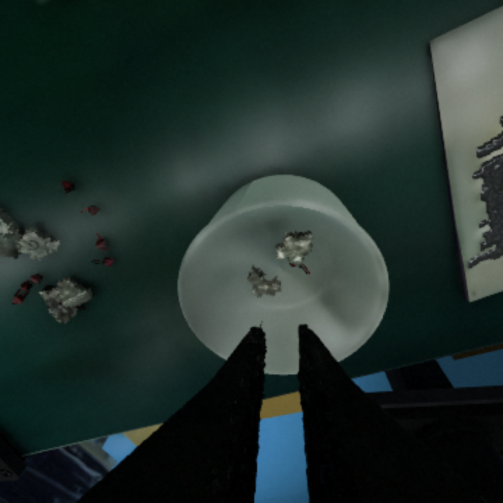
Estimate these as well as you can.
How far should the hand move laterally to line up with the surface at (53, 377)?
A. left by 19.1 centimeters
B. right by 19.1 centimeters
A.
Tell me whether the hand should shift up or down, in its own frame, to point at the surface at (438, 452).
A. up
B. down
B.
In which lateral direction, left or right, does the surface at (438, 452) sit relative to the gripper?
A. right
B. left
A.
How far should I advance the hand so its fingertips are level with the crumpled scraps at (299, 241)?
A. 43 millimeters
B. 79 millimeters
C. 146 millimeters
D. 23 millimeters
A.
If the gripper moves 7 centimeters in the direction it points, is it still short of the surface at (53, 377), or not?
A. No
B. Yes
B.
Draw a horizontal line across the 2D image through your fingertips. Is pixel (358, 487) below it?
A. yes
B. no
A.
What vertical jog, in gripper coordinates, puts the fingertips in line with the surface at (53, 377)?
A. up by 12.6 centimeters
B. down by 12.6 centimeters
B.
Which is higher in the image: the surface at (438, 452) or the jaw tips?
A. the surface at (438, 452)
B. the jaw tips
B.
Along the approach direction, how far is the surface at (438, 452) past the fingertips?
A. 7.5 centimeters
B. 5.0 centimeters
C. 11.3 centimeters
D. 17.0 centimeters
B.
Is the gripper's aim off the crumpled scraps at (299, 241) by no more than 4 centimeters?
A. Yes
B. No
A.
